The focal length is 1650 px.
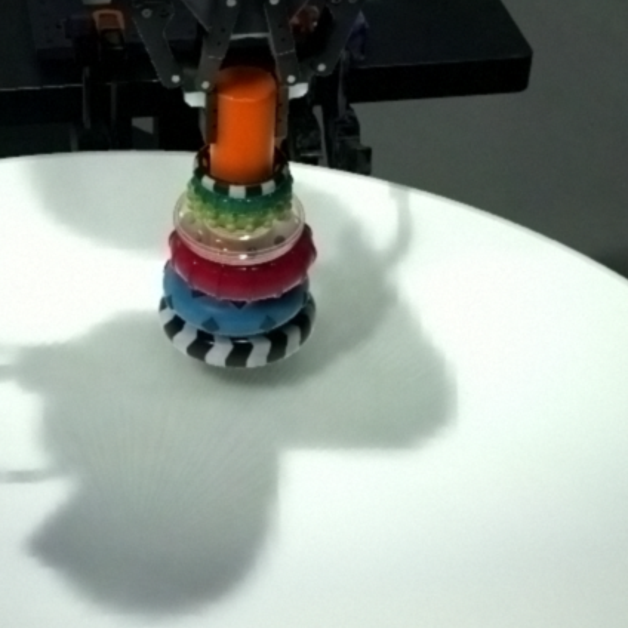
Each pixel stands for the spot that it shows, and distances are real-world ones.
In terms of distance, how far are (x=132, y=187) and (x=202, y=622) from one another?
1.477 ft

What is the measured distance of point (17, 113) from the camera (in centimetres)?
144.7

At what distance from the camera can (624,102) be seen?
2.680 metres

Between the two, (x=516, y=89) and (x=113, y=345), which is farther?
(x=516, y=89)

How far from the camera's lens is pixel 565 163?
2808 millimetres

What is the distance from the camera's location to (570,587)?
3.171 feet

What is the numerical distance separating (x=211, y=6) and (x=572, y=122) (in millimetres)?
1885

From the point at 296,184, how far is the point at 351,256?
0.340 ft

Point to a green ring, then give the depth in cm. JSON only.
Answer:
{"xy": [216, 200], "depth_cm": 101.5}

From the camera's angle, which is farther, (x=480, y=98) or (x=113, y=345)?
(x=480, y=98)

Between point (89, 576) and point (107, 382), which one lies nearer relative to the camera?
point (89, 576)

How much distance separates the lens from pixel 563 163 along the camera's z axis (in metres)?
2.810

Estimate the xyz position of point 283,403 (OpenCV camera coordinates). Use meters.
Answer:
(-0.020, 0.059, 1.084)

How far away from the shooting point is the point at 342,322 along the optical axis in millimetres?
1157

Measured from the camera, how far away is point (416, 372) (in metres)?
1.117

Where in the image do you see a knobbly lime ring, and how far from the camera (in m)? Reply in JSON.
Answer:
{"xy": [258, 219], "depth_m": 1.023}

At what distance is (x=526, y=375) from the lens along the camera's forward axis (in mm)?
1121

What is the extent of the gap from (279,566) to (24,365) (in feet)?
0.811

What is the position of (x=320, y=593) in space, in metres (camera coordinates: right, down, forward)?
(0.004, 0.161, 0.952)
